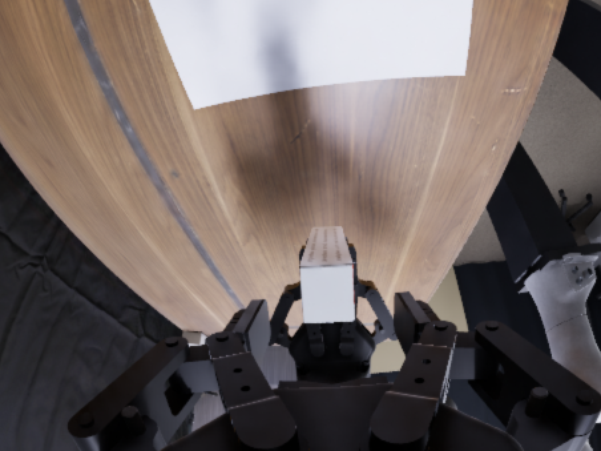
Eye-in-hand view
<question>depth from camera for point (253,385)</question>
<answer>Roughly 2.8 inches.</answer>
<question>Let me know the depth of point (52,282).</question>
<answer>Roughly 20.7 inches.</answer>
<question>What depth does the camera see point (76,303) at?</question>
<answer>Roughly 23.5 inches.</answer>
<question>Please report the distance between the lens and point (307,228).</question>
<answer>Roughly 18.5 inches.</answer>
